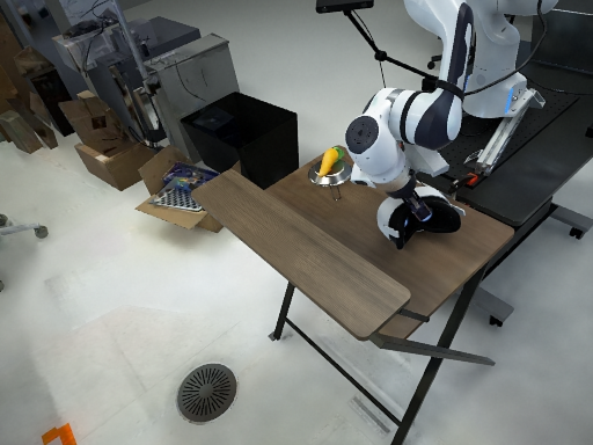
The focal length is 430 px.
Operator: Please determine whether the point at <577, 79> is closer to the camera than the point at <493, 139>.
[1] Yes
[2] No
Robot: 2
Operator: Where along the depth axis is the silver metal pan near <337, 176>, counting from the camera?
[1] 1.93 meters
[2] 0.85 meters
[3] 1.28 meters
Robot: 3
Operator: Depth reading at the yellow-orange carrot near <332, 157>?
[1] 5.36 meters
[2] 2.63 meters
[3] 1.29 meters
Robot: 3
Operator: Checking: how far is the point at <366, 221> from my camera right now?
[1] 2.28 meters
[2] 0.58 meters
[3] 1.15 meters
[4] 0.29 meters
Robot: 3
